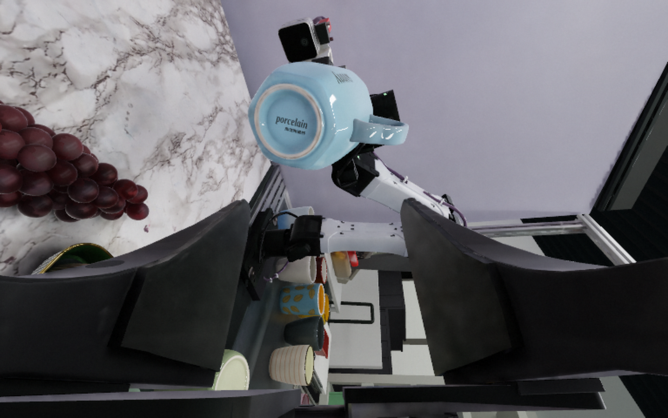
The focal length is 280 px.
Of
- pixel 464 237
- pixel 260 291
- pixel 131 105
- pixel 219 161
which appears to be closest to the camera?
pixel 464 237

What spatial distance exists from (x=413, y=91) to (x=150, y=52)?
1.876 ft

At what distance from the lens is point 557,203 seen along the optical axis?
902mm

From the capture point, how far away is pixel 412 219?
0.419ft

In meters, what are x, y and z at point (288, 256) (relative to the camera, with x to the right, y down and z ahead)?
(-0.099, 0.103, 0.616)

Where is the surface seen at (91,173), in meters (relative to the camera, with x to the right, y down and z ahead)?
(-0.218, -0.032, 0.255)

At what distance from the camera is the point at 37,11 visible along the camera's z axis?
0.261 metres

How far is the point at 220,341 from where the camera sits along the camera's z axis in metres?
0.113

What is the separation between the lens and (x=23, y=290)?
4.3cm

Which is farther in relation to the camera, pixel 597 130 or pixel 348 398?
pixel 597 130

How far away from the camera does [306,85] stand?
17.2cm

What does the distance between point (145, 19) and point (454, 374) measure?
0.523 meters

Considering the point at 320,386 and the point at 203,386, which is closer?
the point at 203,386

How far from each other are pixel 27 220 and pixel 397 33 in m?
0.709

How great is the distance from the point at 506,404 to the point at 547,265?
0.110 feet

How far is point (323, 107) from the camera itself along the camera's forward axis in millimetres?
174

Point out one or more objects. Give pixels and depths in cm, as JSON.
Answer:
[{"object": "cream mug", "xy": [293, 359], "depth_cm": 68.2}, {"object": "dark red grapes", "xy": [71, 189], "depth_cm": 24.0}, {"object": "dark grey mug", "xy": [303, 330], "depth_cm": 78.1}, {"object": "light blue mug", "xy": [291, 108], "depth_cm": 18.0}, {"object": "patterned mug", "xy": [293, 295], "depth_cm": 77.5}]

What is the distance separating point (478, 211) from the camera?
3.087 ft
